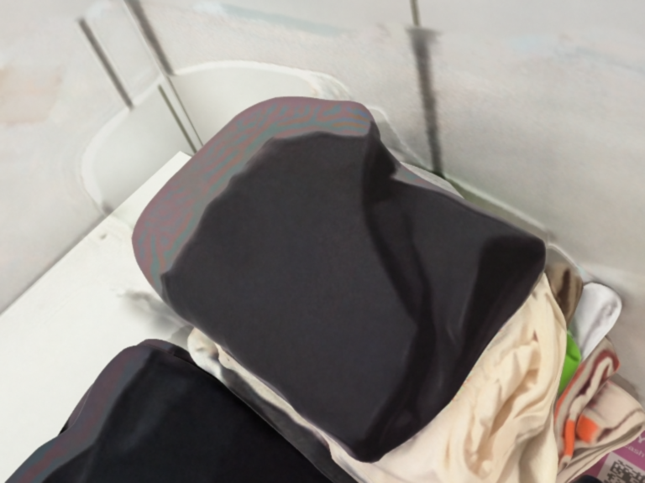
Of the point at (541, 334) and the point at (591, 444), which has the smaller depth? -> the point at (541, 334)
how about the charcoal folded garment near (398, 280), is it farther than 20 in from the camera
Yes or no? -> no
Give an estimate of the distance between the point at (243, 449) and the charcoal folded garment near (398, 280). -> 6.4 in
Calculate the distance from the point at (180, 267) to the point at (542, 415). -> 8.2 in
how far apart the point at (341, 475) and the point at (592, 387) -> 6.9 in
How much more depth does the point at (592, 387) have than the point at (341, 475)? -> 2.2 in
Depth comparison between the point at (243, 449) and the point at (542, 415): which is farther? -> the point at (243, 449)
